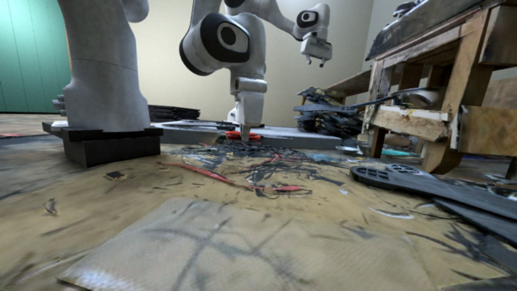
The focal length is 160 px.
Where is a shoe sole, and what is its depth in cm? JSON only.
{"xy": [341, 111], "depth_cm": 74.2}
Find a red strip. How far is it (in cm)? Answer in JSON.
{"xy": [215, 175], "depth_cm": 30.0}
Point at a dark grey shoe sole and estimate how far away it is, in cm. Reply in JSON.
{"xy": [382, 176], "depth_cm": 31.9}
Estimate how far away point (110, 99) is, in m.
0.331
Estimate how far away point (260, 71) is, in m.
0.386
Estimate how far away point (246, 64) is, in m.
0.367
